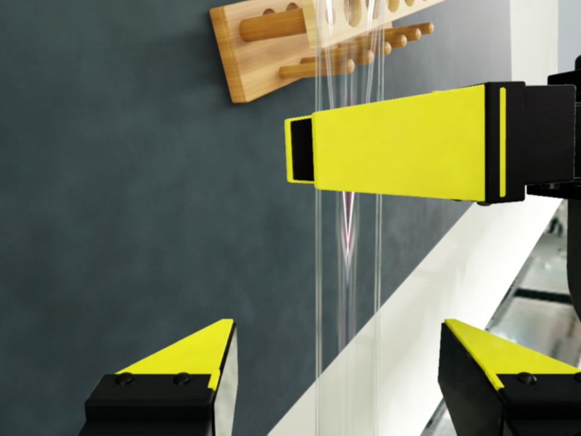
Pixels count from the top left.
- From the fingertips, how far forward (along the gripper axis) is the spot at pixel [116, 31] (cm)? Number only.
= 18.8
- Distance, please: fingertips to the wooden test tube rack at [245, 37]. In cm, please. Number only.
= 27.5
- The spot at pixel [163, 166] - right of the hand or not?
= Nope
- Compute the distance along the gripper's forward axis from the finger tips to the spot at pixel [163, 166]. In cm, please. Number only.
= 20.5
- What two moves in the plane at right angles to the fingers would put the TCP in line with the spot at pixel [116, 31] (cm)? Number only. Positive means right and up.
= [-11.5, 10.2]
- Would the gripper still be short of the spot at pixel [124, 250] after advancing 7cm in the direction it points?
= Yep
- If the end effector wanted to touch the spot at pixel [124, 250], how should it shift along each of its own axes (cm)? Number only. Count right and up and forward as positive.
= [-11.6, -2.5, 17.5]
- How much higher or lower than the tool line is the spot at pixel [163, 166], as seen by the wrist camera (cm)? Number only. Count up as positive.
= 2.2
